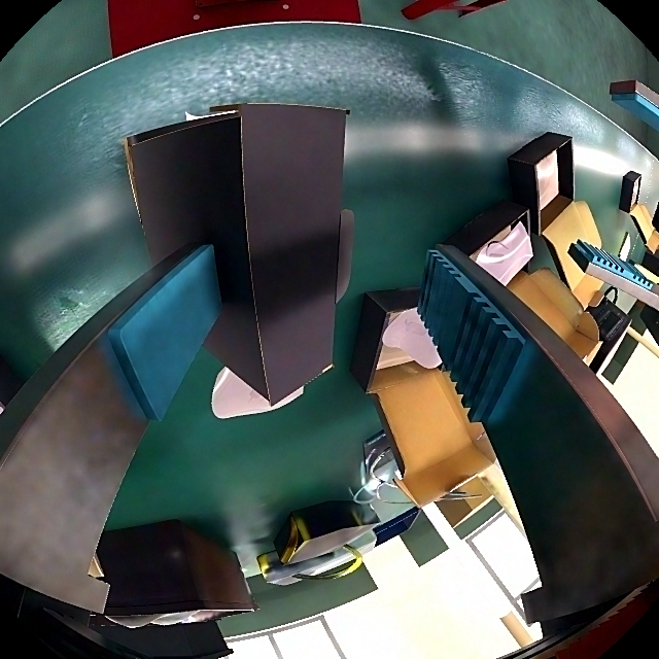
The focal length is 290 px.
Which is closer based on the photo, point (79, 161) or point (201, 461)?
point (79, 161)

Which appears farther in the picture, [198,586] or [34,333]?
[198,586]

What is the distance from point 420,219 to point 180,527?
0.508 metres

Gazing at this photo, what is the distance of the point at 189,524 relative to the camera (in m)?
0.363

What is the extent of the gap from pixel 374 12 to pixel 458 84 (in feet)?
3.142

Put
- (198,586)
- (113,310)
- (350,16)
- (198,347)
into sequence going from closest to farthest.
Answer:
(113,310), (198,347), (198,586), (350,16)

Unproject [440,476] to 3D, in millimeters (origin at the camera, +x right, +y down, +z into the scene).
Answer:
(102, 135, 234)

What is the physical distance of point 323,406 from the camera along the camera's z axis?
1.026 ft

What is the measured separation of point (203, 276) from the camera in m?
0.071

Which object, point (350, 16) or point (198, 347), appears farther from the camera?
point (350, 16)

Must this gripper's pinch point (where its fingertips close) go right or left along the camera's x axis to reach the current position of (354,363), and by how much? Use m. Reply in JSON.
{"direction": "right", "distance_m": 0.027}

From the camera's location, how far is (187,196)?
7.7 cm

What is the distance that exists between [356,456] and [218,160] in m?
0.438

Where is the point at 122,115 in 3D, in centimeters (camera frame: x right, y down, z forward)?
(-11.6, -12.0, 10.3)

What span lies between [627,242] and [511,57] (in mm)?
1073

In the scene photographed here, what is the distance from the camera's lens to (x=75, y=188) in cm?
11.2

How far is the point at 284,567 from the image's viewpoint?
0.545 m

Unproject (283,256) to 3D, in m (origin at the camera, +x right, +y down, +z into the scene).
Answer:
(-0.013, -0.020, 0.079)

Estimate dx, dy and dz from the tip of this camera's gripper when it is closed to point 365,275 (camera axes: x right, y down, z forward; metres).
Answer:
(0.032, -0.030, 0.155)

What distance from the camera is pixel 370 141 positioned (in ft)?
0.571

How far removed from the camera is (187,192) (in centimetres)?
7.6

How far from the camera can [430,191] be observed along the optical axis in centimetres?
21.6

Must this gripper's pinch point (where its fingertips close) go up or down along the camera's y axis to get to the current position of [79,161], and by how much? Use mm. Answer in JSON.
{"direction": "up", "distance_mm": 82}

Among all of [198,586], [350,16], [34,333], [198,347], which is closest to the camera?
[198,347]

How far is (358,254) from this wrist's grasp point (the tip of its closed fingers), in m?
0.151

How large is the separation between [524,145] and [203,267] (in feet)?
1.122

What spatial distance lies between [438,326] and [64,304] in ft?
0.730
